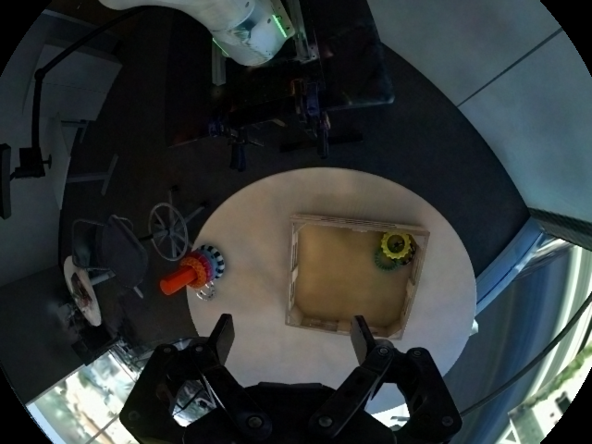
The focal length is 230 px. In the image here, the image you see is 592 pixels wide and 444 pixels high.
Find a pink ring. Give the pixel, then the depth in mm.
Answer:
[196,254], 551 mm

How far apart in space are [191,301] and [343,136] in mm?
1209

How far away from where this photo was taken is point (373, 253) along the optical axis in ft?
1.648

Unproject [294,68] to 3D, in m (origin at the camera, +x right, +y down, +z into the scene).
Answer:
(-0.003, -0.354, 0.443)

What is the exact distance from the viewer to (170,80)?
1.761 feet

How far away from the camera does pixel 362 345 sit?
0.121 metres

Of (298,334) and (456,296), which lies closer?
(456,296)

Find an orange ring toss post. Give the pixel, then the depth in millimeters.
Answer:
(186,276), 500 millimeters

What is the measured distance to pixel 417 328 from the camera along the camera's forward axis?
50.8 cm

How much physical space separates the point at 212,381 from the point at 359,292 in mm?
502

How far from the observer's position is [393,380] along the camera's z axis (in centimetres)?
9.7

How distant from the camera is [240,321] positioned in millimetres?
651

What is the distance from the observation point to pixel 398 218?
18.79 inches

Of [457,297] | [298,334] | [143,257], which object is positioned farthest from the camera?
[143,257]

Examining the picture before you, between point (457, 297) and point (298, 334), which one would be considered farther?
point (298, 334)

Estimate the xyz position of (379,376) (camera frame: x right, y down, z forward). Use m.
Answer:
(0.040, 0.074, 0.086)

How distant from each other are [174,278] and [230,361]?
1.498ft

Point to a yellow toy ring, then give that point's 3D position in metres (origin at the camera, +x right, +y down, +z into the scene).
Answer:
(404, 236), at (0.240, 0.032, 0.462)

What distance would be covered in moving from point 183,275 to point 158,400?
48.4 centimetres

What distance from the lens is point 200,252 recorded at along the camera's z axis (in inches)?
22.64

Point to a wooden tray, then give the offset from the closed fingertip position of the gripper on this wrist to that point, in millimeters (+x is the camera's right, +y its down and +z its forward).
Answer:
(341,287), offset (116, 89, 375)
